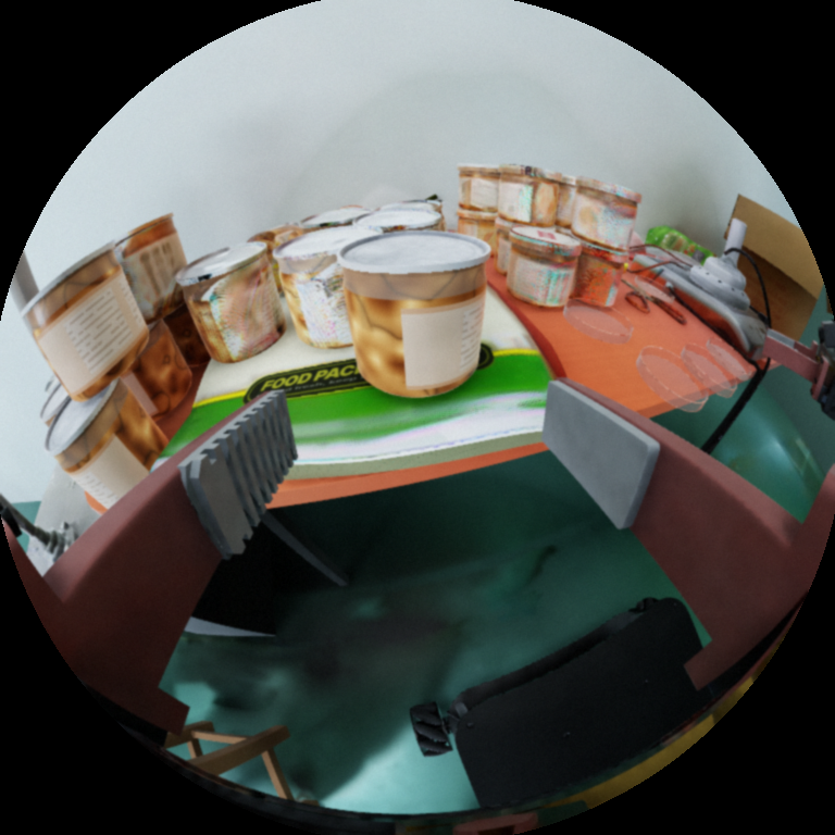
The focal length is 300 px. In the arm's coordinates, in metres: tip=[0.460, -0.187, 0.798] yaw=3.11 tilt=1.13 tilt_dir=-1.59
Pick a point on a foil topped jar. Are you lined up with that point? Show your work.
Foil topped jar: pixel (237, 312)
Spot straight below the gripper: (426, 621)
Gap right in the image ~ -0.129 m
Gap up in the image ~ 0.138 m
Image right, in the arm's axes = (cos(yaw), sin(yaw)) = (cos(3.11), sin(3.11)) = (-1.000, 0.032)
Image up, in the arm's axes = (-sin(yaw), cos(yaw)) = (-0.032, -1.000)
Move = gap right * image right + gap up * image up = -0.129 * (-1.000, 0.032) + 0.138 * (-0.032, -1.000) = (0.125, -0.142) m
Target = tip + move = (0.460, -0.187) + (0.125, -0.142) = (0.585, -0.329) m
Length of the move = sqrt(0.125**2 + (-0.142)**2) = 0.189 m
Lined up (within 0.02 m)? 0.189 >= 0.02, so no
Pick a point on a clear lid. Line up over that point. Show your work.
Clear lid: pixel (584, 316)
Spot straight below the gripper: (426, 621)
Gap right in the image ~ 0.210 m
Gap up in the image ~ 0.229 m
Image right, in the arm's axes = (cos(yaw), sin(yaw)) = (cos(3.11), sin(3.11)) = (-1.000, 0.032)
Image up, in the arm's axes = (-sin(yaw), cos(yaw)) = (-0.032, -1.000)
Move = gap right * image right + gap up * image up = 0.210 * (-1.000, 0.032) + 0.229 * (-0.032, -1.000) = (-0.217, -0.222) m
Target = tip + move = (0.460, -0.187) + (-0.217, -0.222) = (0.243, -0.409) m
Length of the move = sqrt((-0.217)**2 + (-0.222)**2) = 0.310 m
Already lined up (within 0.02 m)? 0.310 >= 0.02, so no
